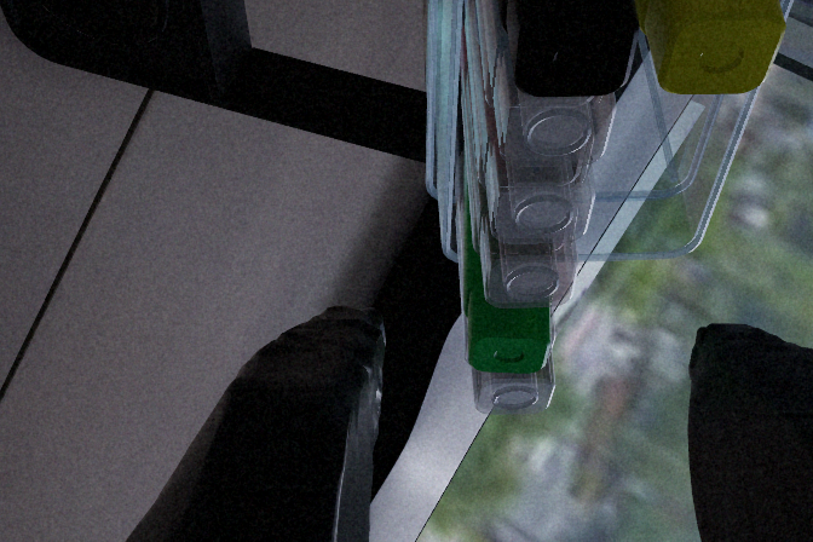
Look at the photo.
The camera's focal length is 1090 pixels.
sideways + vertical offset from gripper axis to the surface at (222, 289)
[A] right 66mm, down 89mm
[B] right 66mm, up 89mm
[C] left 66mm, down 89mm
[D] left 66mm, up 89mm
[C]

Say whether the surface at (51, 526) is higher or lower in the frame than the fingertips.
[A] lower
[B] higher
[A]

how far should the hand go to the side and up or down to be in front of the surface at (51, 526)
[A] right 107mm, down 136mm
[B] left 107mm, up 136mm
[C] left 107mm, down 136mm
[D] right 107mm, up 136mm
[C]

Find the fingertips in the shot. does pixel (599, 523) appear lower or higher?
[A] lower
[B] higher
[A]

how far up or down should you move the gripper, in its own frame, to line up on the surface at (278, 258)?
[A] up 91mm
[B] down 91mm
[B]

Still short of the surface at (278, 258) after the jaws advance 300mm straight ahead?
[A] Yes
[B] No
[B]

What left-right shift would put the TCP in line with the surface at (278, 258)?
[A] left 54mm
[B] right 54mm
[A]

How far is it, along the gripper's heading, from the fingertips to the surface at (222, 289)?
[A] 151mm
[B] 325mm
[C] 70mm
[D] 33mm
[A]

